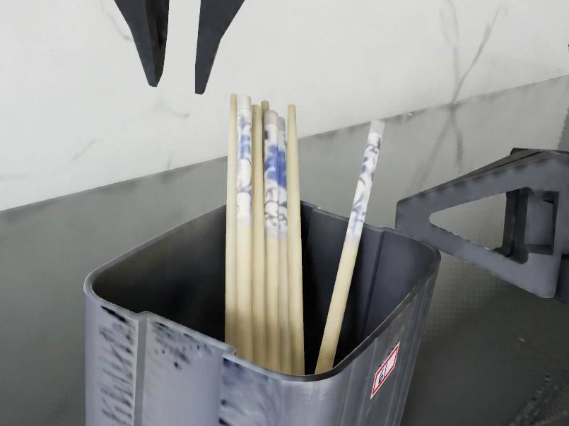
- The wooden chopstick at pixel [274, 304] — depth?
- 34.4 cm.
- How far away from the viewer does point [8, 300] sit?
- 48.8 cm.
- I want to know how far point [560, 243] is from the camera.
- 33.1 cm.
- Quick check: how far is point [552, 287] from the wooden chopstick at pixel [274, 304]?
- 13.0 cm.
- Compare the depth of point [25, 347] and point [122, 229]; which is closer to the camera?
- Point [25, 347].
- Estimate the camera's range to point [70, 180].
- 66.3 cm.
- For this image, determine the depth of point [552, 287].
- 33.3 cm.
